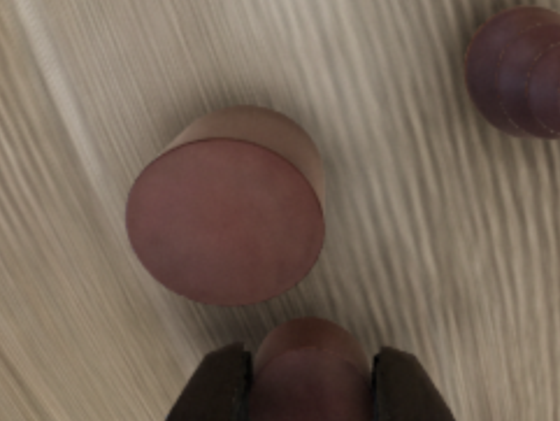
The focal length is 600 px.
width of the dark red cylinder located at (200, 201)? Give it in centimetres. 4.0 cm, roughly.
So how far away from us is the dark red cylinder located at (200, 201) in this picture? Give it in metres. Approximately 0.115 m.
